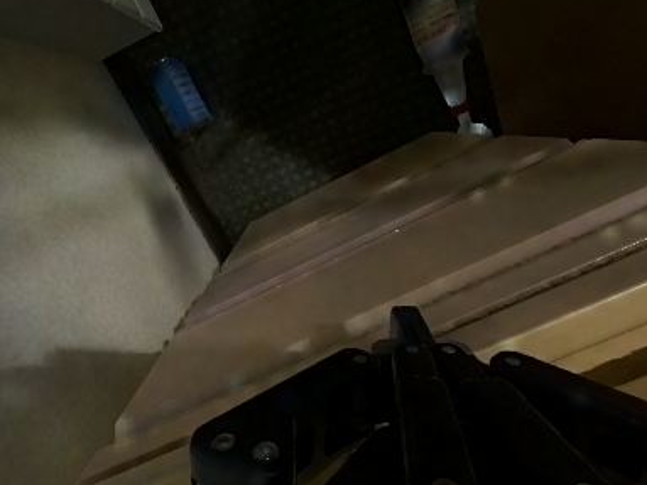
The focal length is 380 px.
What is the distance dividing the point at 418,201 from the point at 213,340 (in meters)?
0.222

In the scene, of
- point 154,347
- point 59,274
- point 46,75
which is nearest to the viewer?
point 59,274

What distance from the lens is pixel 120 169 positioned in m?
0.558

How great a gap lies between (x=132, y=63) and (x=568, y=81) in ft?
2.388

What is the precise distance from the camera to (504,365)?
0.359ft

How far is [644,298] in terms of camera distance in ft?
0.468

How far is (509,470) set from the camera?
74 millimetres

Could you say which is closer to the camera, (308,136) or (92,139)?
(92,139)

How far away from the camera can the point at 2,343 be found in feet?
0.940

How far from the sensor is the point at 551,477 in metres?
0.065

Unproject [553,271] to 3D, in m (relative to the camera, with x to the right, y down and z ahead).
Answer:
(0.105, 0.014, 0.174)

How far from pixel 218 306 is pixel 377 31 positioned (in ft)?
2.055

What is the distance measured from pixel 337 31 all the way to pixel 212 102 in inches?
10.85

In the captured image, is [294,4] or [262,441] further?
[294,4]

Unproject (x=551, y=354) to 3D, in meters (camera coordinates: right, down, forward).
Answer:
(0.090, 0.045, 0.149)

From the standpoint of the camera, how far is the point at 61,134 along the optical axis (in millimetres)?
464

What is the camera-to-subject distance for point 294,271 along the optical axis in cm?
36.0

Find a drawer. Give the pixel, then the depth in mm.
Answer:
(352,223), 405 mm
